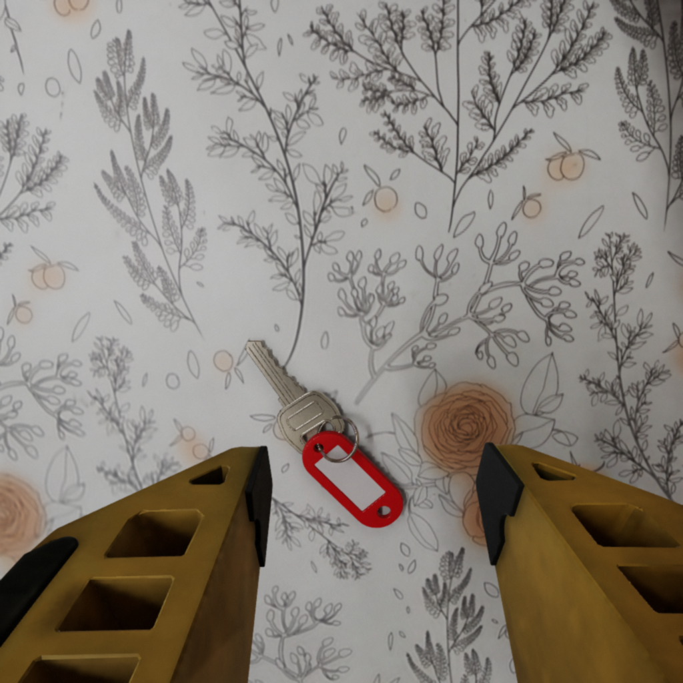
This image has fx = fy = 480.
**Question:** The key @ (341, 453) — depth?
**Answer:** 19.5 cm.

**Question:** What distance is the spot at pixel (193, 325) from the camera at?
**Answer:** 19.2 cm.

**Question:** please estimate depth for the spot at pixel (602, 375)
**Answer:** 19.2 cm.

